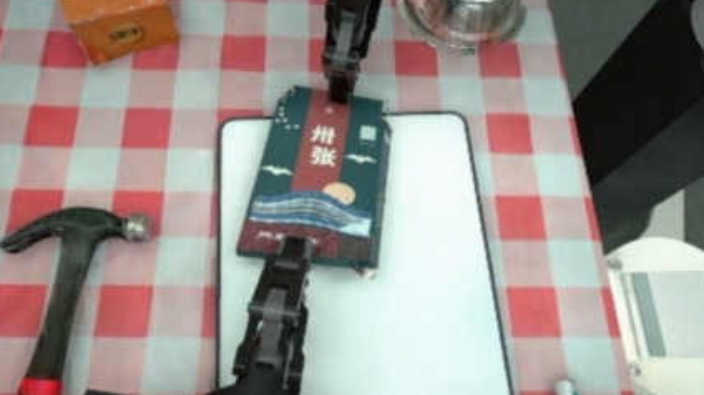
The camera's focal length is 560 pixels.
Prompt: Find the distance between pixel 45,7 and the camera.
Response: 53.3 centimetres.

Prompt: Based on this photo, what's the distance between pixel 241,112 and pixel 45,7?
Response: 22.2 centimetres.

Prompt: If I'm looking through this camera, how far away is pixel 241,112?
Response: 50.7 centimetres.

